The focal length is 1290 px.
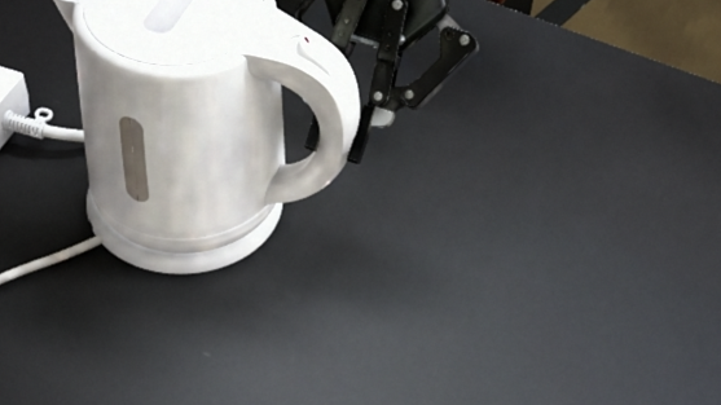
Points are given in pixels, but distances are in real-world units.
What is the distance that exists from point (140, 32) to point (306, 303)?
214mm

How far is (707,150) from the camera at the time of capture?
0.97 metres

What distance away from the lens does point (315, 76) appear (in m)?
0.76

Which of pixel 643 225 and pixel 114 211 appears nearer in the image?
pixel 114 211

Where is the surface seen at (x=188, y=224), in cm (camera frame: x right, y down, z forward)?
(-11.0, 1.4, 83.0)

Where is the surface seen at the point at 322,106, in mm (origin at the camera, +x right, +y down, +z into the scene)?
(-23, -58, 777)

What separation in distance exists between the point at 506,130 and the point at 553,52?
0.336 feet

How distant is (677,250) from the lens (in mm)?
903

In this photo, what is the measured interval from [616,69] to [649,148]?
8.9 cm

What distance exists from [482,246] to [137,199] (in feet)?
0.79

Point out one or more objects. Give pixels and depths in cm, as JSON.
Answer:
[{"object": "white electric kettle", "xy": [161, 115], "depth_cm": 76.2}, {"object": "kettle power cable", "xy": [45, 260], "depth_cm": 86.3}]

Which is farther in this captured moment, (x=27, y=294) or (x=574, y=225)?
(x=574, y=225)

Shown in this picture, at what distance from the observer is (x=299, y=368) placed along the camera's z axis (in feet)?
2.69

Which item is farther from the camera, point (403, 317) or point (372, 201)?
point (372, 201)

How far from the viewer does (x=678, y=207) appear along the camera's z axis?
3.053ft

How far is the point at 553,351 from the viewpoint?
83.9cm

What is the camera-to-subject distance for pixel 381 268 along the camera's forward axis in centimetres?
87.9

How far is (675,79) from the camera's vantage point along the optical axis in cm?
102.5
